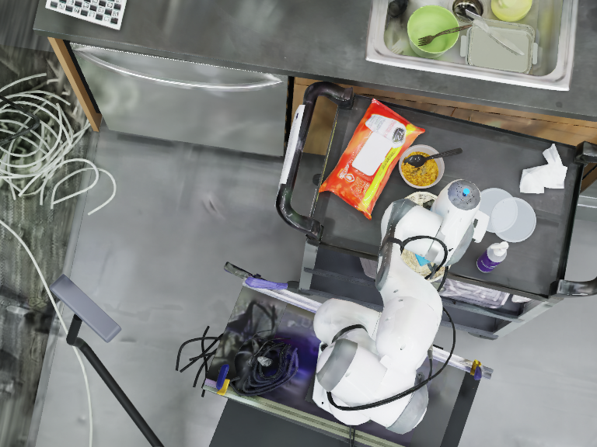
Input: I'm about to grab the plastic lid at 522,218. How wide is it?
Output: 0.12 meters
Input: How far into the scene is the white crumpled napkin at 546,174, counting from the camera?
Output: 2.59 meters
Input: What's the depth to the dishwasher door at 152,97?
Output: 2.97 meters
